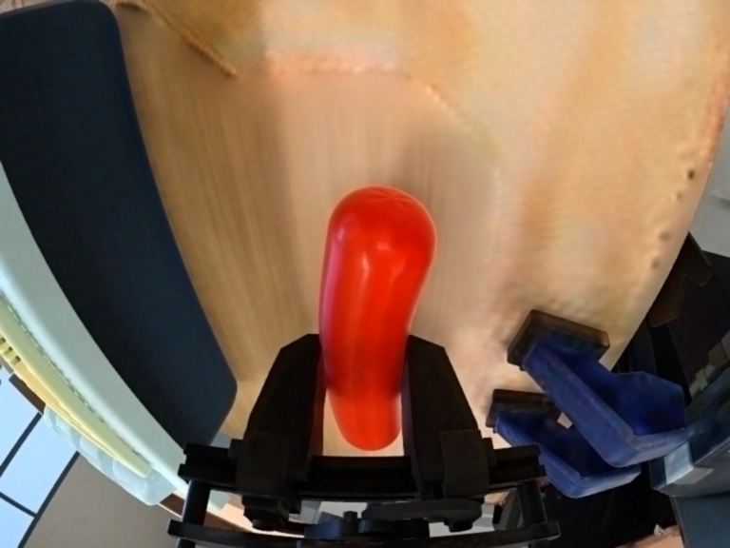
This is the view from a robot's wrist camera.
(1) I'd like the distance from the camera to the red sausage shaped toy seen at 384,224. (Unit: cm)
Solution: That's 7.6 centimeters.
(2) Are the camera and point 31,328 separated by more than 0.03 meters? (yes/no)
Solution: yes
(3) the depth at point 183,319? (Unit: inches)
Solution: 6.1 inches, roughly.
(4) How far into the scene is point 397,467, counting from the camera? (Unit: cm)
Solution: 8.5 centimeters.
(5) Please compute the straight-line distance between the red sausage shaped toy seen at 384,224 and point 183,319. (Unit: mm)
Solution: Around 121 millimeters.
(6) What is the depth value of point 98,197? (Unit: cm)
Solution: Roughly 9.9 centimeters.
